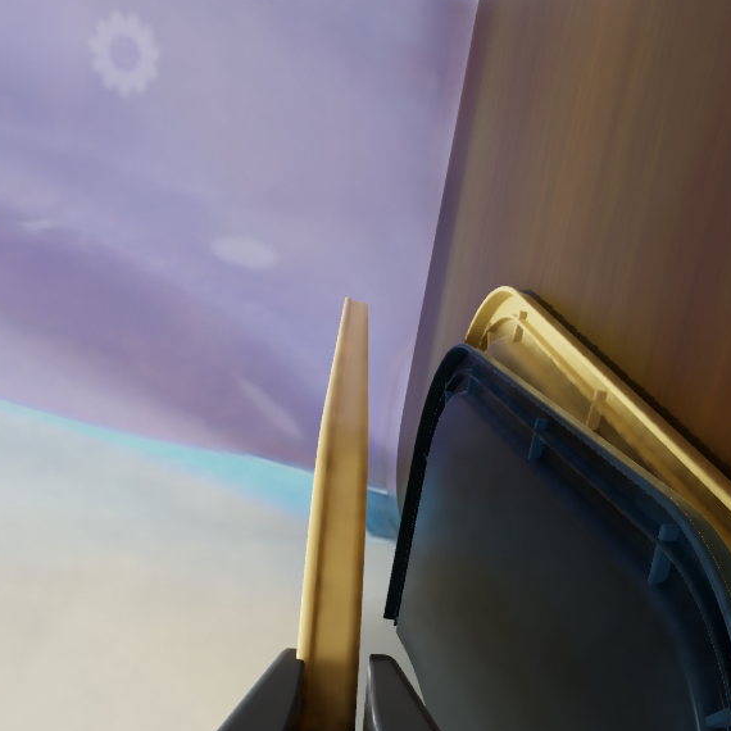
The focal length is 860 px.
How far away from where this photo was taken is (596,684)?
161mm

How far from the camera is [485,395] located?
0.905ft

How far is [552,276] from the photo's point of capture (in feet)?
0.862

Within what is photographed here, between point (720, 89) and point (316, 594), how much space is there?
0.136 m

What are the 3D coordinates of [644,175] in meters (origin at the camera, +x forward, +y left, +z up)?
(0.207, -0.068, 0.046)

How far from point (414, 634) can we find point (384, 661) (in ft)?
0.698

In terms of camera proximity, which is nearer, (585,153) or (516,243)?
(585,153)

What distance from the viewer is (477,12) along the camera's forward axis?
0.427 meters

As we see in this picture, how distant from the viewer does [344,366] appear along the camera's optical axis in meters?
0.180

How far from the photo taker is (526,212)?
0.298 m

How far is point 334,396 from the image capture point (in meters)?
0.149

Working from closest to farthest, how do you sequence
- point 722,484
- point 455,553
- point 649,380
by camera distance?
point 722,484, point 649,380, point 455,553

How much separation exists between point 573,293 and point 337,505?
145 millimetres

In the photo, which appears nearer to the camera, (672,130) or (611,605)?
(611,605)

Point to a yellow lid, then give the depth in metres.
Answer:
[332, 698], 0.103 metres

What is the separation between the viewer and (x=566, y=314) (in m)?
0.246

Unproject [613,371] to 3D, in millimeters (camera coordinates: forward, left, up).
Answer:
(209, -61, -1)

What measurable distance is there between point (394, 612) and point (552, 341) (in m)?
0.159
